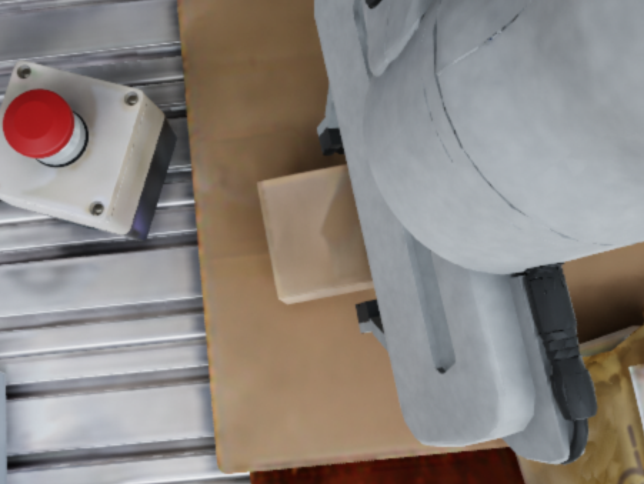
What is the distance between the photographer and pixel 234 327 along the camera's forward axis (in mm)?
354

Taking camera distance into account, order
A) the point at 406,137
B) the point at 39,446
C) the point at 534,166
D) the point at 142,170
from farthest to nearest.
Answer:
the point at 39,446 → the point at 142,170 → the point at 406,137 → the point at 534,166

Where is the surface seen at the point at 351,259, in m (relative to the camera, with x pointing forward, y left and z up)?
(0.299, -0.014, -0.008)

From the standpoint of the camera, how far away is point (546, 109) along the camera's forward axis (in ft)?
0.420

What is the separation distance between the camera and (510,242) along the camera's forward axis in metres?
0.166

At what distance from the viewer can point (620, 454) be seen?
29.7 centimetres

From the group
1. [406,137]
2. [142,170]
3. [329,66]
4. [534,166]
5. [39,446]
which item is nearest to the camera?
[534,166]

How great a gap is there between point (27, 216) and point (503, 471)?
315 mm

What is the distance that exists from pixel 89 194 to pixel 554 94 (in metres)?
0.241

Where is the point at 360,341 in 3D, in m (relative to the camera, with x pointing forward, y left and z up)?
(0.352, -0.021, -0.056)

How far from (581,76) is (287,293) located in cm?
20.0

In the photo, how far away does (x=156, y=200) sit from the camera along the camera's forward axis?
371mm

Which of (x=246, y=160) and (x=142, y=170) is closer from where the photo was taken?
(x=142, y=170)

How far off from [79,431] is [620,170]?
1.080ft

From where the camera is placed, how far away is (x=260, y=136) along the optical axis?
37.0 cm

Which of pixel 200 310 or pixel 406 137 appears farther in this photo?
pixel 200 310

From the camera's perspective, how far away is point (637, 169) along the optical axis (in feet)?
0.406

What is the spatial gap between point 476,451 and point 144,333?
0.201m

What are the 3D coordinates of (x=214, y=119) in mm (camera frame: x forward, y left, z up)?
(372, 64, 73)

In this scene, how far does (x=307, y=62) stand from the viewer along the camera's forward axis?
0.376m

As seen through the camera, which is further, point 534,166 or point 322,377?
point 322,377

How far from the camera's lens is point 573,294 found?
0.354m

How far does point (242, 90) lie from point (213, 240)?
0.091 meters
